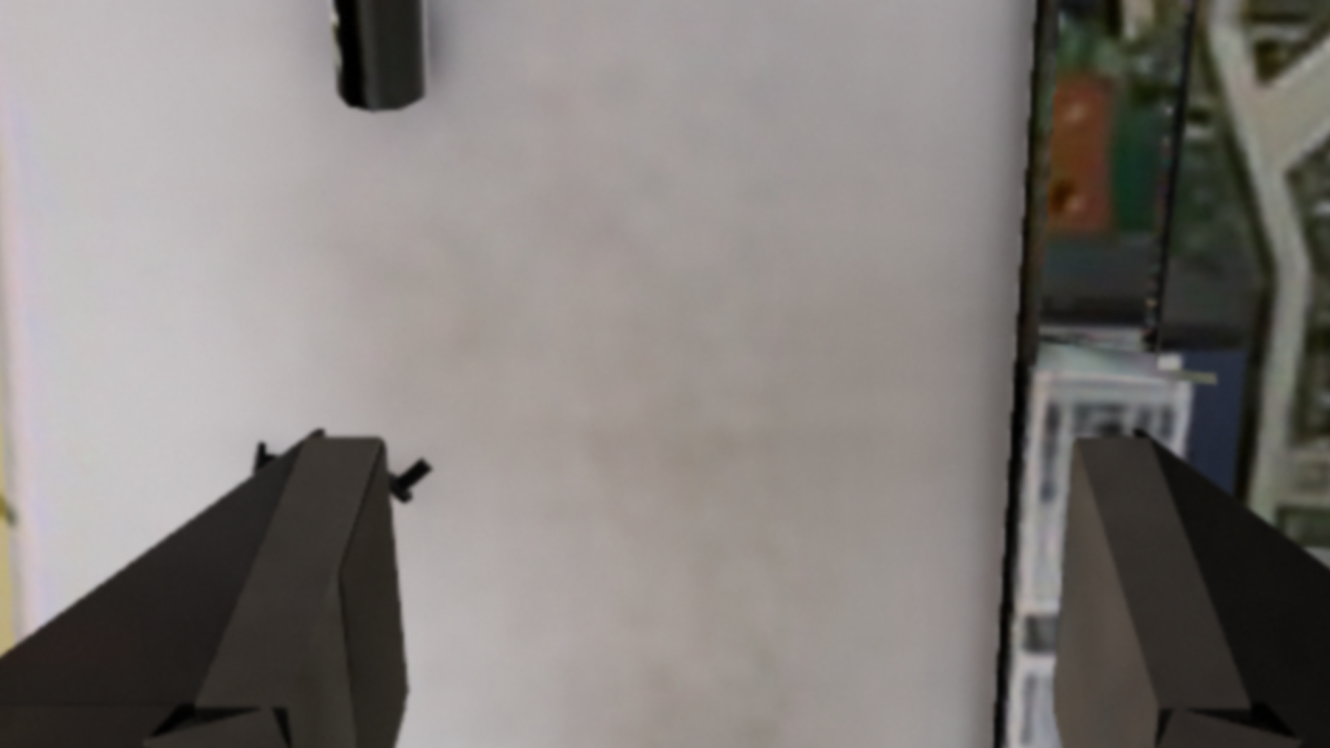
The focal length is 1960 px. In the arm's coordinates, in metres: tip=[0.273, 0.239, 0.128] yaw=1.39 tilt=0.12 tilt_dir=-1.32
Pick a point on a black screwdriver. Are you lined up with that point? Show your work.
Black screwdriver: at (388, 43)
Where the gripper would land: (787, 269)
Offset right in the picture ≈ -0.040 m
Offset up in the picture ≈ 0.028 m
Picture right, in the arm's axes = (cos(yaw), sin(yaw)) = (cos(1.39), sin(1.39)) = (0.180, 0.984)
Picture up, in the arm's axes = (-sin(yaw), cos(yaw)) = (-0.984, 0.180)
Move = offset right × picture right + offset up × picture up = -0.040 × (0.180, 0.984) + 0.028 × (-0.984, 0.180) = (-0.035, -0.034) m
New position = tip + move = (0.273, 0.239) + (-0.035, -0.034) = (0.238, 0.205) m
Distance to move = √((-0.035)² + (-0.034)²) = 0.049 m
Lined up (within 0.02 m)? 0.049 ≥ 0.02, so no
